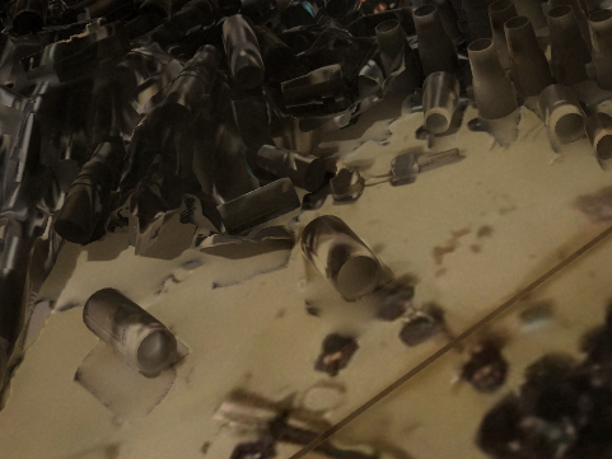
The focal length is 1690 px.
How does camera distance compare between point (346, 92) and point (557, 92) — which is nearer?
point (557, 92)

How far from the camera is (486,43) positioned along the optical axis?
1.035m

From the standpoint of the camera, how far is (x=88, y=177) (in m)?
1.037

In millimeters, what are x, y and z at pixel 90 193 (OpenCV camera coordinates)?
(-131, -22, 1029)

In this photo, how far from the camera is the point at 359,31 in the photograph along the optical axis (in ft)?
3.825

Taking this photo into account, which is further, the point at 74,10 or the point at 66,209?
the point at 74,10

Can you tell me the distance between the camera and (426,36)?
3.590ft

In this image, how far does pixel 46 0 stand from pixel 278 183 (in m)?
0.300

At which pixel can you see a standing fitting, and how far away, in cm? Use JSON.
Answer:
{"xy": [607, 32], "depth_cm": 101.0}

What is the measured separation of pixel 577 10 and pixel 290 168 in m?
0.210

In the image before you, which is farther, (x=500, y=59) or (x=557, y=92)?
(x=500, y=59)

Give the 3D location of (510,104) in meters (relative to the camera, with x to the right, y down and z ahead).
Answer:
(0.126, -0.077, 1.041)

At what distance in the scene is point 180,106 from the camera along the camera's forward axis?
105.1cm

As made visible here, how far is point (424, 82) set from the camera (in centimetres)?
107.1

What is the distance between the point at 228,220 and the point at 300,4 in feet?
0.855

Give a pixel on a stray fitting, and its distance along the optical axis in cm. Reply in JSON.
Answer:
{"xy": [117, 326], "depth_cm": 93.1}

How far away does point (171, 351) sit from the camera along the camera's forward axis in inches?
36.65

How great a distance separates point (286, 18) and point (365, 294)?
356 millimetres

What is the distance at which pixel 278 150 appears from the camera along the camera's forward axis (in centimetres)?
104.4
